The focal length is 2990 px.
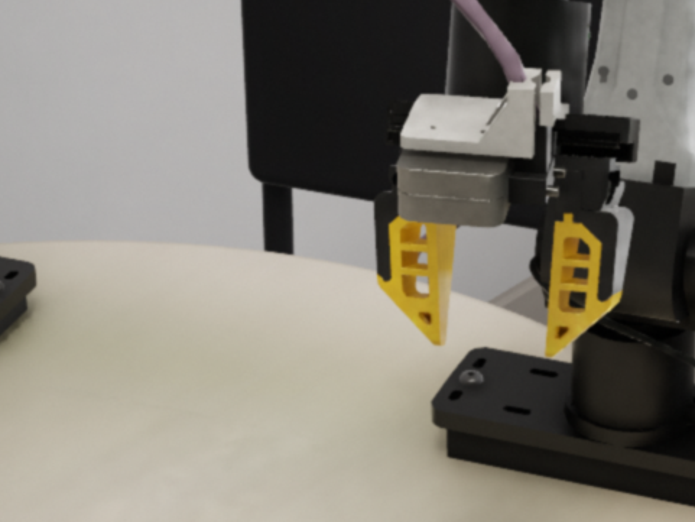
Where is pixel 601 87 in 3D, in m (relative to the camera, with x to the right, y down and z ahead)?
(0.122, -0.083, 1.438)

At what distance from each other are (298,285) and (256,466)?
195 mm

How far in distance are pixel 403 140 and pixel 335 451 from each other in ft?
1.456

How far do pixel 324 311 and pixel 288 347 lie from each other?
0.045 m

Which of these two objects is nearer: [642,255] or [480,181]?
[480,181]

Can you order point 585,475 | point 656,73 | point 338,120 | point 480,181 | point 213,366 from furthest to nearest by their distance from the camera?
point 338,120 → point 213,366 → point 585,475 → point 656,73 → point 480,181

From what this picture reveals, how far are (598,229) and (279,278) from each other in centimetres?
55.5

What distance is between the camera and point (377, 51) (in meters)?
2.021

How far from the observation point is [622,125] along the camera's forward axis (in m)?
1.180

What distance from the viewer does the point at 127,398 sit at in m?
1.610

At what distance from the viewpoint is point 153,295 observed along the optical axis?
1.710 metres

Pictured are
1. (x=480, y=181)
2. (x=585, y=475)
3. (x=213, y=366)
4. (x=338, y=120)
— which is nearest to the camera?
(x=480, y=181)

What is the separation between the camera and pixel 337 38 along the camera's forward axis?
6.656 ft

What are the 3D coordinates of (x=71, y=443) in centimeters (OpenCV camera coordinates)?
(-14.5, 9.6, 157.1)

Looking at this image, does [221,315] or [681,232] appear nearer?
[681,232]

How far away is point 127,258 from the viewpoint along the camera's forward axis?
1751 millimetres

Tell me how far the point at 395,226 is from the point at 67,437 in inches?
16.50

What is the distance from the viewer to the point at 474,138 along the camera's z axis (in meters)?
1.135

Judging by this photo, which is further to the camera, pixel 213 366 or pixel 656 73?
pixel 213 366

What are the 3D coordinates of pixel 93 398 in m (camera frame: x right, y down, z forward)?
(-0.137, 0.074, 1.611)

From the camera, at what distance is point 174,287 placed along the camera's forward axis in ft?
5.640

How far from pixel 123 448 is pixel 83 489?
0.043 m

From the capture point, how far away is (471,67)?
1.199 meters
